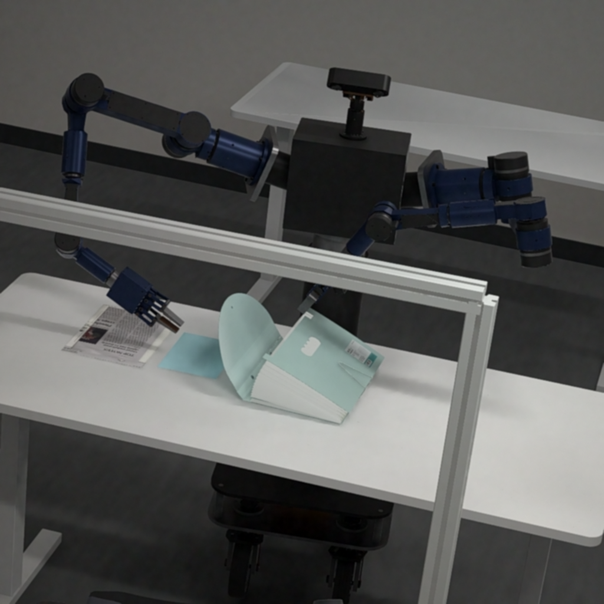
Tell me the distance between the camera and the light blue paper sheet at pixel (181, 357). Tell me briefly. That's 4.20 m.
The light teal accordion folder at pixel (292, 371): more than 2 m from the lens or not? Yes.
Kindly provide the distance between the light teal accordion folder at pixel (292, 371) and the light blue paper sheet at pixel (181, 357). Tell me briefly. Just about 0.35 m.
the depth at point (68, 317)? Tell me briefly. It's 4.34 m away.
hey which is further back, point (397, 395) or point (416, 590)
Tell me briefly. Looks like point (416, 590).
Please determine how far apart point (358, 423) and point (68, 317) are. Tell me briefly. Approximately 0.84 m.
